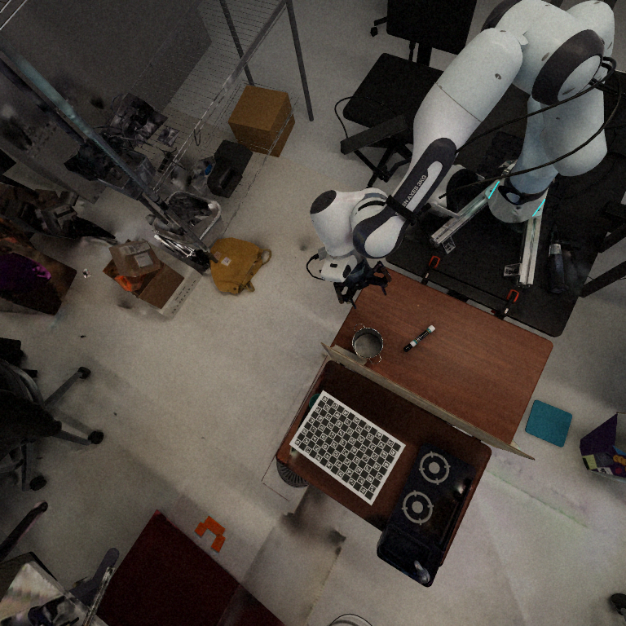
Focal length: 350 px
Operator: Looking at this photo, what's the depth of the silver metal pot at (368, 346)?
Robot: approx. 1142 mm
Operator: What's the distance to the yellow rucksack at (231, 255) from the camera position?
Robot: approx. 2138 mm
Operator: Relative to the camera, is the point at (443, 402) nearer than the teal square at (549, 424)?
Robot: yes
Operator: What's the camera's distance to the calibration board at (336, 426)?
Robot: approx. 1100 mm
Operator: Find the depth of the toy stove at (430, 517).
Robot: approx. 1061 mm
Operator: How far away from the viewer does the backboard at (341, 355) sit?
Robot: approx. 1002 mm
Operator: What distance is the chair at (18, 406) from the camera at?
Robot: approx. 1470 mm
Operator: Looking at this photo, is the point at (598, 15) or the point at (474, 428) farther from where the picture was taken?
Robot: the point at (474, 428)
